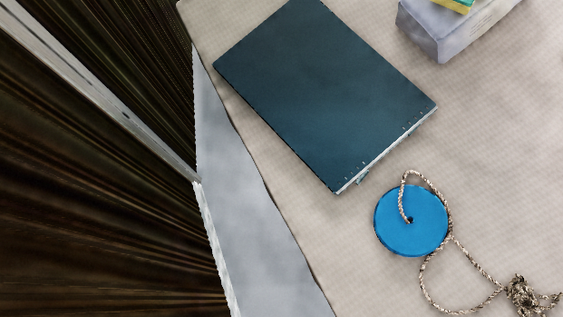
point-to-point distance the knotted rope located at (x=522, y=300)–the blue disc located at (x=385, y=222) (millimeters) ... 205
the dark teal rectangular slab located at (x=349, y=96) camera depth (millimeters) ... 777
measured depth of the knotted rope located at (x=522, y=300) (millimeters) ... 667
